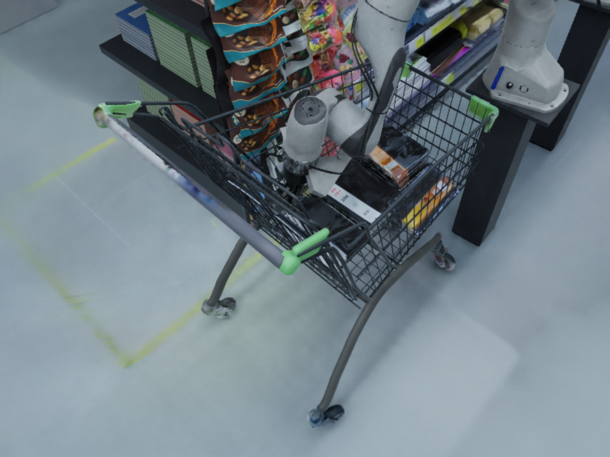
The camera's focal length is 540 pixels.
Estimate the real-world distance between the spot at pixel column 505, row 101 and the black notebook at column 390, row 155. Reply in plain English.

The direct distance between the spot at pixel column 505, row 101 and the black notebook at column 390, row 155 works out to 0.3 metres.

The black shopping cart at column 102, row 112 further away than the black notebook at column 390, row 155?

no

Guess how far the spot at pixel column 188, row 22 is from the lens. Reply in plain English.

The spot at pixel column 188, row 22 is at a depth of 1.4 metres.

